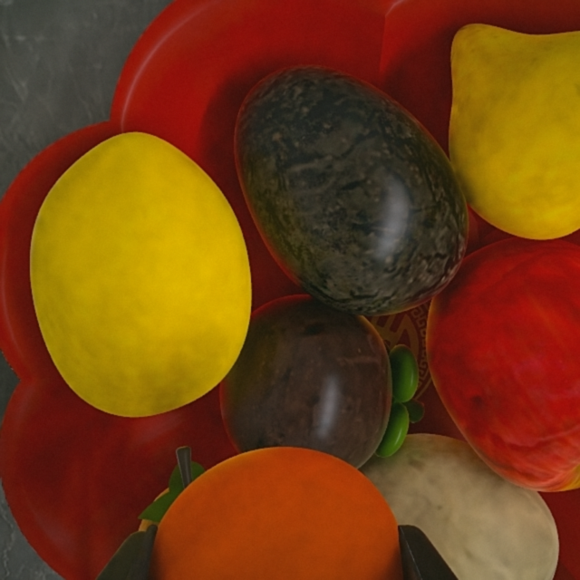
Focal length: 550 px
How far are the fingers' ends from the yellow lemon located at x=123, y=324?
About 6.6 cm.
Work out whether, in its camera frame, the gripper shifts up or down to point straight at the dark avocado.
Direction: up.
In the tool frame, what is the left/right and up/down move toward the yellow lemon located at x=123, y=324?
It's 3.8 cm to the left and 1.6 cm up.
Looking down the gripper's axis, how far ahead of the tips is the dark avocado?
7.3 cm in the pointing direction.
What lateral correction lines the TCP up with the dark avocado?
For the dark avocado: 3.0 cm to the right.
